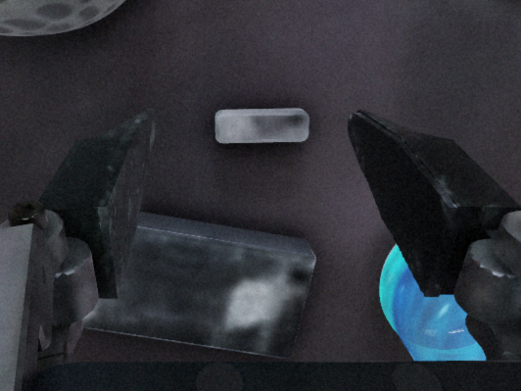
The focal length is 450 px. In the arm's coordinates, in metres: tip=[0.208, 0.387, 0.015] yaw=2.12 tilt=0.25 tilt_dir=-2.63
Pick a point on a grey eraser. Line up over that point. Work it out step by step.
Grey eraser: at (238, 126)
Going straight down, the gripper lands at: (239, 95)
Offset right in the picture ≈ 0.000 m
Offset up in the picture ≈ -0.012 m
Picture right, in the arm's axes = (cos(yaw), sin(yaw)) = (cos(2.12), sin(2.12)) = (-0.522, 0.853)
Picture up, in the arm's axes = (-sin(yaw), cos(yaw)) = (-0.853, -0.522)
Move = offset right × picture right + offset up × picture up = 0.000 × (-0.522, 0.853) + (-0.012) × (-0.853, -0.522) = (0.010, 0.006) m
New position = tip + move = (0.208, 0.387) + (0.010, 0.006) = (0.218, 0.393) m
Length of the move = √(0.010² + 0.006²) = 0.012 m
Lined up before the move (within 0.02 m)? 0.012 < 0.02, so yes
